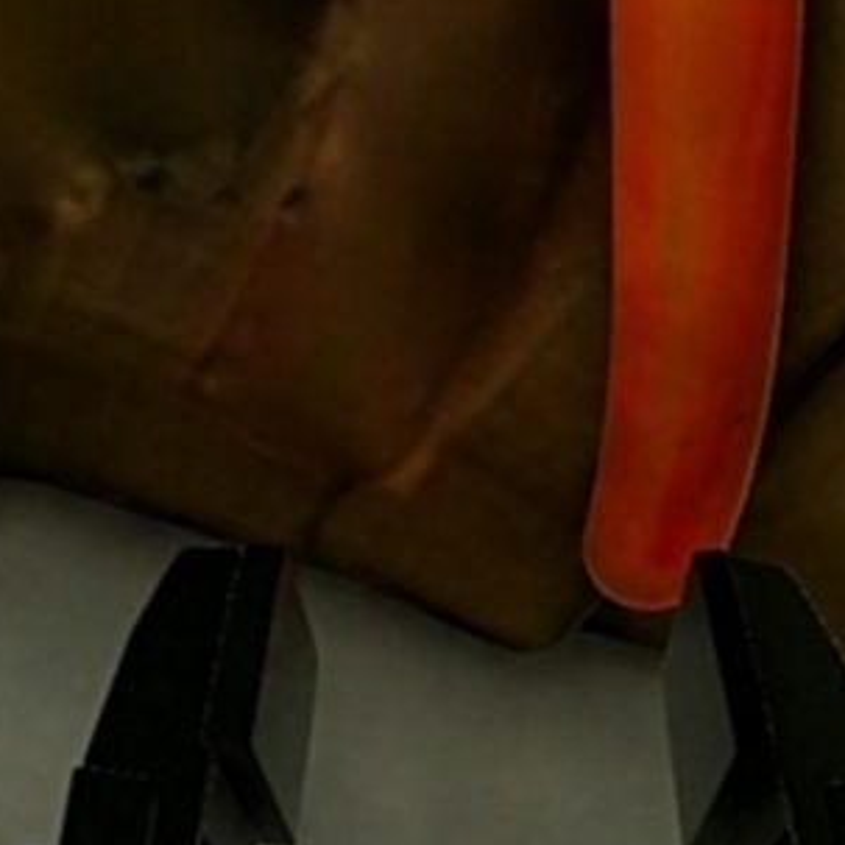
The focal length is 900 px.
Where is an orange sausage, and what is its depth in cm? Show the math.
Location: (684, 361)
Opposite edges: (613, 237), (786, 245)
Span in pixels = √((786 − 613)² + (245 − 237)²) = 173 px
Physical span ≈ 2.3 cm
Distance from the camera = focal length × physical span / span in pixels = 900 × 2.3 / 173 = 12.0 cm
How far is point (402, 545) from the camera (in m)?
0.174
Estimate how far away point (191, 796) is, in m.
0.078
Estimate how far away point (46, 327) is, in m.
0.152
